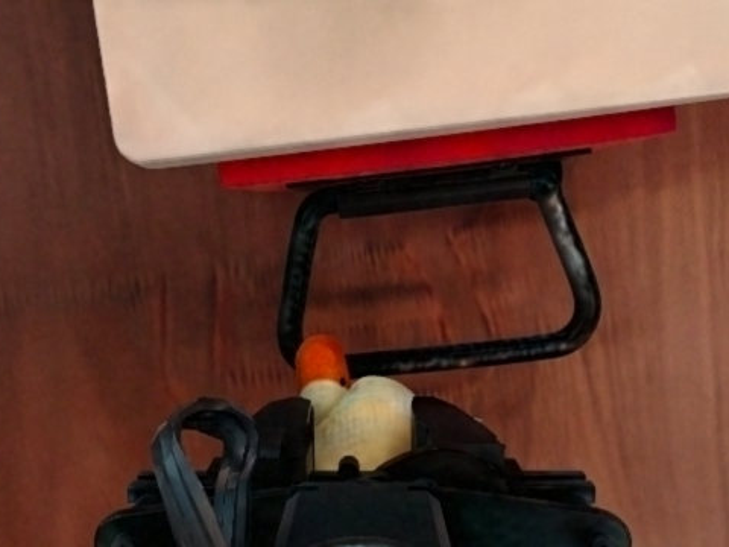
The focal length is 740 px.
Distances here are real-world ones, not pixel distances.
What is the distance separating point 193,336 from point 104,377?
0.037 m

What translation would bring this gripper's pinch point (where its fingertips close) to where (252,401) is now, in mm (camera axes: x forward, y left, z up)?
(71, 41, -3)

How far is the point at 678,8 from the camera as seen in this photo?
0.165m

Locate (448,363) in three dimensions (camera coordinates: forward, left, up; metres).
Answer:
(0.236, -0.027, -0.029)

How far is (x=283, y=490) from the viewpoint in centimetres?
14.0

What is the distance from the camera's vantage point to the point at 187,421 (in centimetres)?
10.8

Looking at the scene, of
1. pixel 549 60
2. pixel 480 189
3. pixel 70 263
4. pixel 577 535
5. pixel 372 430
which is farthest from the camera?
pixel 70 263

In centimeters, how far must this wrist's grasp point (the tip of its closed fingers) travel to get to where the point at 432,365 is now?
4.2

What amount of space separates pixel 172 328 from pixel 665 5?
19.3cm

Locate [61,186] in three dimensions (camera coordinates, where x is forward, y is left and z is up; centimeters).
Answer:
(26.7, 11.0, 3.2)

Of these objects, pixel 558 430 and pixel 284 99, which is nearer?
pixel 284 99

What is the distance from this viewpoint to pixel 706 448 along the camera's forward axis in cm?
27.9

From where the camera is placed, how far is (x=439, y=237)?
0.887ft

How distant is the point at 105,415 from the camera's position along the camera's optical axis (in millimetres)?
275

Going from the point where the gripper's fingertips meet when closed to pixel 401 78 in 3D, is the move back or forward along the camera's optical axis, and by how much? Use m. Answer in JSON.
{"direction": "back", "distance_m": 0.039}

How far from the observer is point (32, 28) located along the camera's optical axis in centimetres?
26.2

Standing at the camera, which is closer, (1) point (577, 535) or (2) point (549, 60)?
(1) point (577, 535)

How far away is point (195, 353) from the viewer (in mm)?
273

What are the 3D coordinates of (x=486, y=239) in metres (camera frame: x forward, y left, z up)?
(0.271, -0.045, 0.013)

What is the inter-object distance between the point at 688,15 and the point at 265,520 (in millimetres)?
141

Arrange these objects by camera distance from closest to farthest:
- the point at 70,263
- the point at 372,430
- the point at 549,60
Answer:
the point at 549,60 < the point at 372,430 < the point at 70,263

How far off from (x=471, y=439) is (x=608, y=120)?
0.086 metres

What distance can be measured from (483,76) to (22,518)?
236mm

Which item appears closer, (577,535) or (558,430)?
(577,535)

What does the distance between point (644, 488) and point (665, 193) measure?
0.112 meters

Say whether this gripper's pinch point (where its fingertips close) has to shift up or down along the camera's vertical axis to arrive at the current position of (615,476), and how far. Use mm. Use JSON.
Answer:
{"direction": "down", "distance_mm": 32}

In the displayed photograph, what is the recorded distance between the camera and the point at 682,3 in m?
0.165
